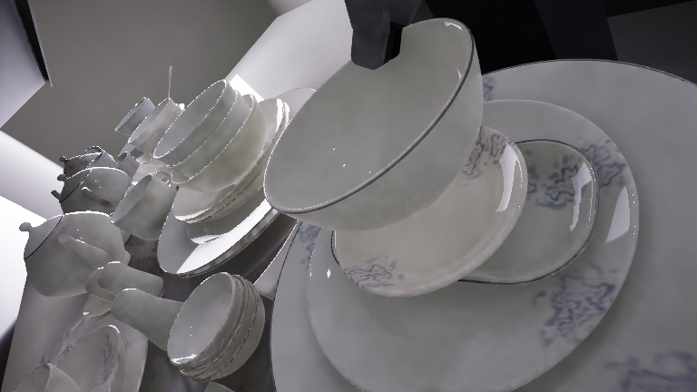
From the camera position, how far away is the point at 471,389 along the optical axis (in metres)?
0.159

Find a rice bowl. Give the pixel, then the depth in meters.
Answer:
(187, 133), 0.462 meters

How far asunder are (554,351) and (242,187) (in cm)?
30.9

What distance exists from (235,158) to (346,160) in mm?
189

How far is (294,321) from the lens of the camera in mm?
259

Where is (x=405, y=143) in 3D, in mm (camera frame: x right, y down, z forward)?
(33, -31, 226)

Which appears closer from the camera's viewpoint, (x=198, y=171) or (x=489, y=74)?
(x=489, y=74)

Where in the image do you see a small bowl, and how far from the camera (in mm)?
[190,338], 305 mm

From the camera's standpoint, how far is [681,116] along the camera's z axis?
176 mm

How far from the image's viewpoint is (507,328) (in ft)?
0.573

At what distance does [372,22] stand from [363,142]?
0.241 feet

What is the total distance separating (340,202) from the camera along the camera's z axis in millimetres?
142

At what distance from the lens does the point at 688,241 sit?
0.149 m

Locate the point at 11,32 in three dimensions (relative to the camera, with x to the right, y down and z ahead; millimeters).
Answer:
(-603, -293, 685)

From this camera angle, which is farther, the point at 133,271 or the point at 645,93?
the point at 133,271

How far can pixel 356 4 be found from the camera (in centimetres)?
17.8

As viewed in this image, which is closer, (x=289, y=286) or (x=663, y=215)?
(x=663, y=215)

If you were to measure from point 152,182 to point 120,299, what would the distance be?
0.218 metres

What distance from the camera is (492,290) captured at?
192 millimetres
